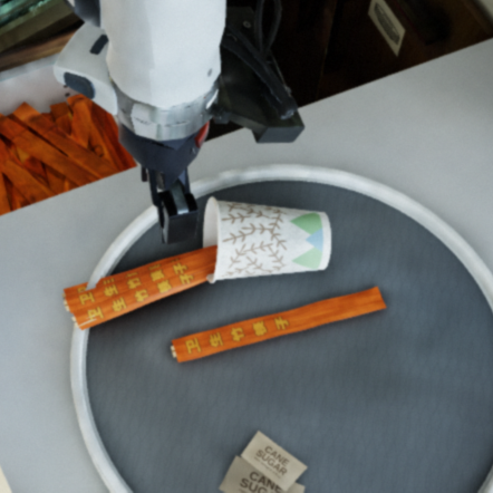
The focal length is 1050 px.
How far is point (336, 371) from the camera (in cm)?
106.3
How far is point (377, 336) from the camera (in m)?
1.08
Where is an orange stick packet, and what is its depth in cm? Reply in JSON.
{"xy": [67, 146], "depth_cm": 137.2}
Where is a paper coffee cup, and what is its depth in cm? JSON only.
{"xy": [261, 239], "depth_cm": 105.8}
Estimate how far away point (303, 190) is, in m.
1.17
